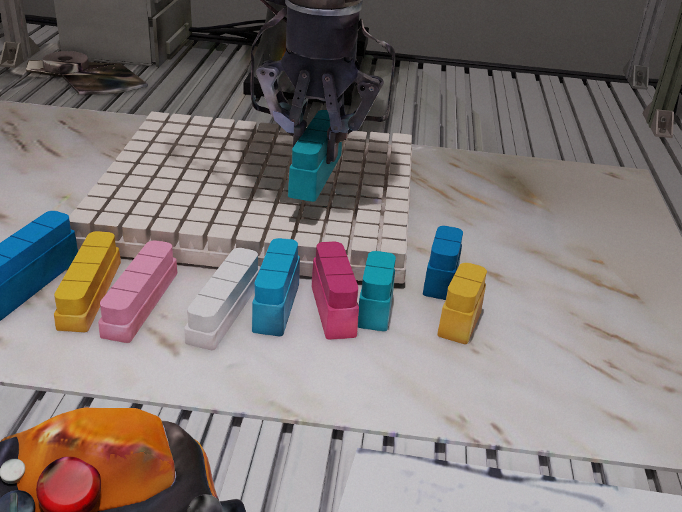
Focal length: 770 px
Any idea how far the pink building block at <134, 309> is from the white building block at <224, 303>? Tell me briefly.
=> That's roughly 0.088 m.
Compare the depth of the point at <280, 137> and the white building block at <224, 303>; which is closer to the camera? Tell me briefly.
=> Looks like the white building block at <224, 303>.
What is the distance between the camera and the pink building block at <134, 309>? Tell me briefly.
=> That's 0.750 m.
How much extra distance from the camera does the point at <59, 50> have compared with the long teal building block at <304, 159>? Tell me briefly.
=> Depth difference is 0.622 m.
